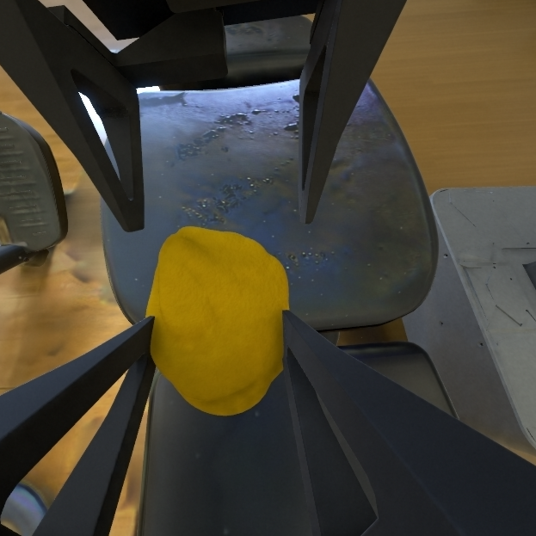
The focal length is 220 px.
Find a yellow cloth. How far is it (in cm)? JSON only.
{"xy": [222, 358], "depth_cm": 8.0}
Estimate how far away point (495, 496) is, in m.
0.023
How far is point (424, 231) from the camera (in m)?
0.217
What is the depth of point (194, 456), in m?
0.154
